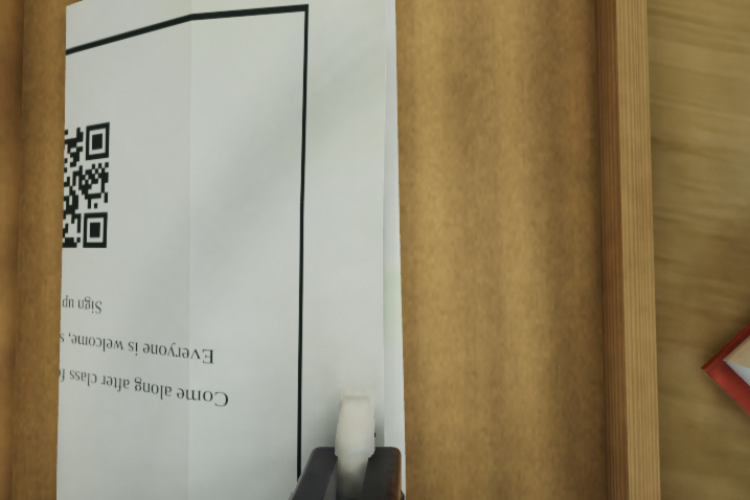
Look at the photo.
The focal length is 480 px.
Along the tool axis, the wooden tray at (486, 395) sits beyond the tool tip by 2.9 centimeters.
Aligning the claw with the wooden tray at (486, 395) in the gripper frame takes 3.6 centimeters right and 1.4 centimeters up.
